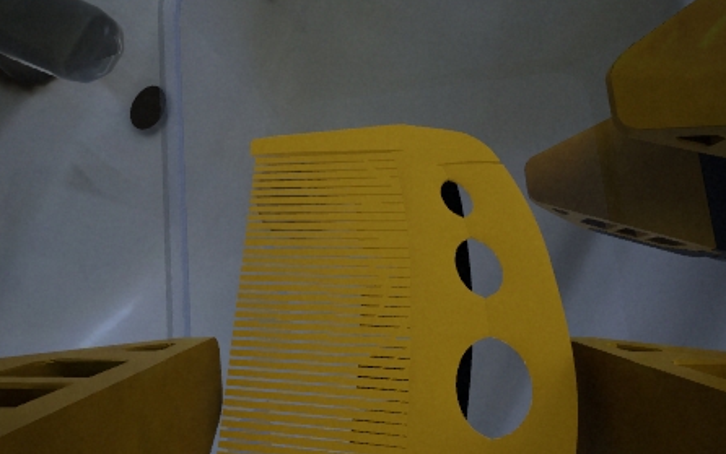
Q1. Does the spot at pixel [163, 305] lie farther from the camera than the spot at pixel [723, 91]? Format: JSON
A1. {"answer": true}

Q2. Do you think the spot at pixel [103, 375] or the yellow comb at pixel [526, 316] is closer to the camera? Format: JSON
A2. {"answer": "spot at pixel [103, 375]"}

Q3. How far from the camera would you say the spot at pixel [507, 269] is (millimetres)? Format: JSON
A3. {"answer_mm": 79}

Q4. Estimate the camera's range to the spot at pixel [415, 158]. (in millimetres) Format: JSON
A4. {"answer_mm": 87}

